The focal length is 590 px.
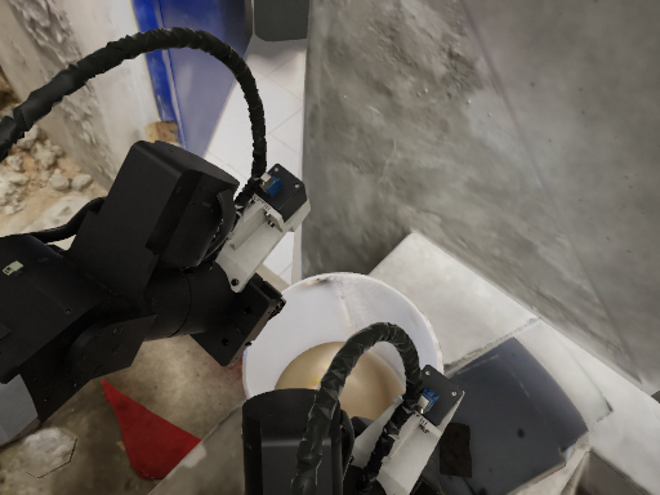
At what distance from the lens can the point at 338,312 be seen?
2.134 feet

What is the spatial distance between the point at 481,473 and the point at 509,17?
48.4cm

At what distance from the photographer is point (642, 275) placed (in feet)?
2.080

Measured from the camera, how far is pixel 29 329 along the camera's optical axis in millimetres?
268

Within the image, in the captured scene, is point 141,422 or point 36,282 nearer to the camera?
point 36,282

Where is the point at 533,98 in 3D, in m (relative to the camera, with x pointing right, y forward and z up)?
(0.202, 0.588, 0.148)

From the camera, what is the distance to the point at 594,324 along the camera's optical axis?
0.728 metres

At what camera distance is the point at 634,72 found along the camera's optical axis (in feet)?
1.660

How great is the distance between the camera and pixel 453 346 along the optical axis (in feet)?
2.482

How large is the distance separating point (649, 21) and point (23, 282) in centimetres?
48.7

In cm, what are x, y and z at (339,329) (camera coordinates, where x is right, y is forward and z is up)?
(1.1, 68.2, -9.4)

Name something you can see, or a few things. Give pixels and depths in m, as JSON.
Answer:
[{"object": "small dark sandpaper", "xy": [462, 463], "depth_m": 0.667}, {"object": "red flat triangle", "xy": [163, 440], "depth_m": 1.471}]

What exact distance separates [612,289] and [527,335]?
13.6 cm

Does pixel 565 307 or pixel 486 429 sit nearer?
pixel 486 429

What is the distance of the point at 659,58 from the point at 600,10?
2.45 inches

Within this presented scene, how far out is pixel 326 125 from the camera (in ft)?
2.745

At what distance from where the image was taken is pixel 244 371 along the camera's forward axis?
0.533 m
